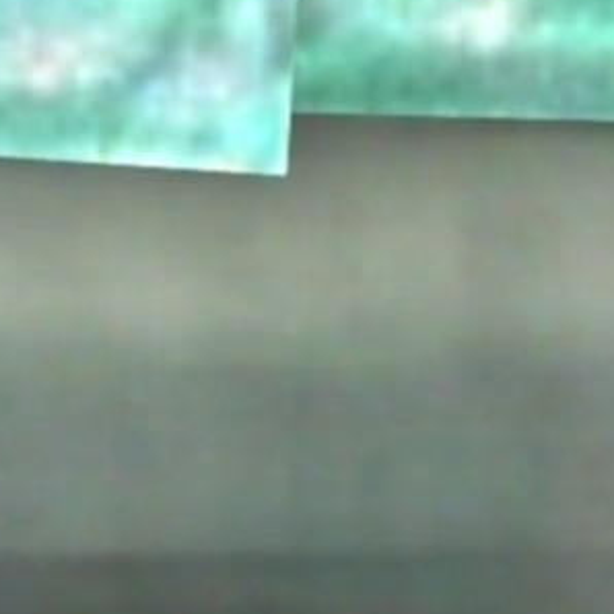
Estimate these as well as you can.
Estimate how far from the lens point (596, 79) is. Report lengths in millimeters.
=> 86 millimeters
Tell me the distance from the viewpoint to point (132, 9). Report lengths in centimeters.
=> 8.7 centimeters
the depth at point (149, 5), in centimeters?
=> 8.7 centimeters
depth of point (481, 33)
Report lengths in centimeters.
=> 8.7 centimeters
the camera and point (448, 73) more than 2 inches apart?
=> yes
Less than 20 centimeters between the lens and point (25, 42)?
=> yes
